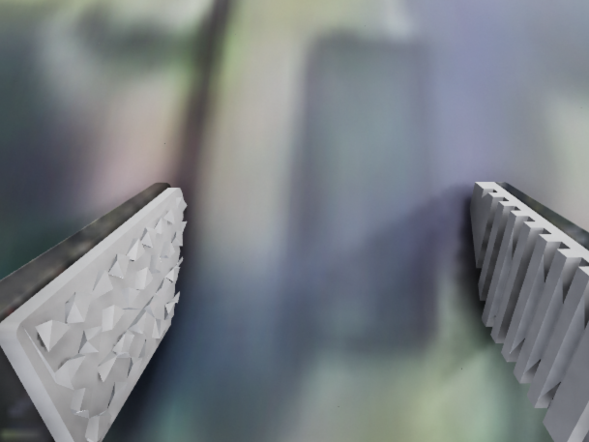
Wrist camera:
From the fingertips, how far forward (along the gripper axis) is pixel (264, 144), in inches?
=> Approx. 0.3 in
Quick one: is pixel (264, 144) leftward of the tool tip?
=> Yes
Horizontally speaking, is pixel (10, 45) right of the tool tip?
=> No
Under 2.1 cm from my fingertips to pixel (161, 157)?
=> No
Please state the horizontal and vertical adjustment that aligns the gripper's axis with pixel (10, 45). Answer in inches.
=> 3.0 in left, 1.5 in up
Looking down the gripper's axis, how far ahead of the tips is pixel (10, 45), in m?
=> Approx. 0.025 m
